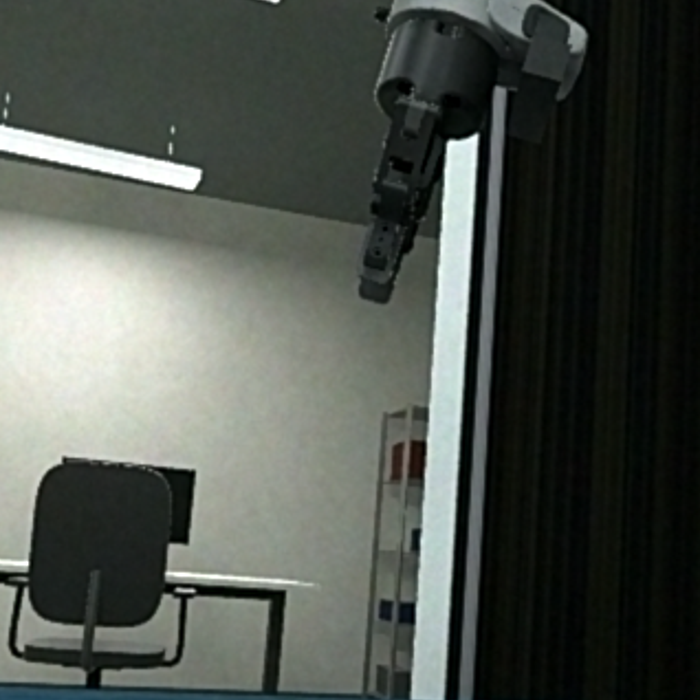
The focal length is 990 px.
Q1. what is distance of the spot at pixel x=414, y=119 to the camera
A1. 59.0cm

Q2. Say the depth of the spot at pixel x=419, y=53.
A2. 63.2cm

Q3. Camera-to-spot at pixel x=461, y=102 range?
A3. 63.1cm

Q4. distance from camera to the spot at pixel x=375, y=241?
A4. 60.6cm

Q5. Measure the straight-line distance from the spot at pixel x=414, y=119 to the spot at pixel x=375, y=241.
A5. 7.5cm

